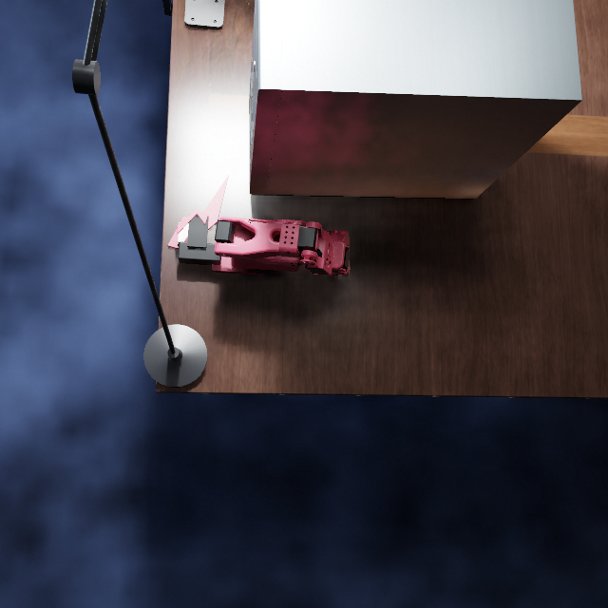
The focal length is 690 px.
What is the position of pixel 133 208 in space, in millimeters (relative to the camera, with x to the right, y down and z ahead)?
(-481, -269, 1946)

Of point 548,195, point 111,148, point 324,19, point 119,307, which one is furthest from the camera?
point 119,307

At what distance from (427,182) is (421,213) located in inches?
3.57

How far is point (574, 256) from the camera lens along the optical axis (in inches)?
49.72

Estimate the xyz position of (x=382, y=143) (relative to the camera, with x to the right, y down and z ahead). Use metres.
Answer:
(0.113, -0.232, 1.000)

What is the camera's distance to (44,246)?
1.90 m

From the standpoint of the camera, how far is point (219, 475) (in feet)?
6.05

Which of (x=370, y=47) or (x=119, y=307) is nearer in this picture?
(x=370, y=47)

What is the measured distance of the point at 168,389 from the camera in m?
1.15

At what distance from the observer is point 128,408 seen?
1850 mm

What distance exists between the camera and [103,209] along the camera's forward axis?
1.94 m

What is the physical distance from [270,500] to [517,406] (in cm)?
74.5

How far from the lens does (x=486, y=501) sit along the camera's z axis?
1908 mm

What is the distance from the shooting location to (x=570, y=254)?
1263 mm

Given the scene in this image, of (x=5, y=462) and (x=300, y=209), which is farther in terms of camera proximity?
(x=5, y=462)

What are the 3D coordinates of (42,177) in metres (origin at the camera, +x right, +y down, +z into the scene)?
(-0.733, -0.355, 1.934)

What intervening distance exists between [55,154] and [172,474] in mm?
950

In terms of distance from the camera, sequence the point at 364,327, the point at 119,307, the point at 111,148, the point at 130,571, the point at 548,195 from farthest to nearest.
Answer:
the point at 119,307 > the point at 130,571 > the point at 548,195 > the point at 364,327 > the point at 111,148

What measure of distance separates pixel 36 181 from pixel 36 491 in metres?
0.84

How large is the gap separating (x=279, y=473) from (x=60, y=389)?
0.63 metres

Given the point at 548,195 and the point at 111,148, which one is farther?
the point at 548,195

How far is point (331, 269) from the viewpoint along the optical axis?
1089 millimetres

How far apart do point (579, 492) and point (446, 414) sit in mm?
436
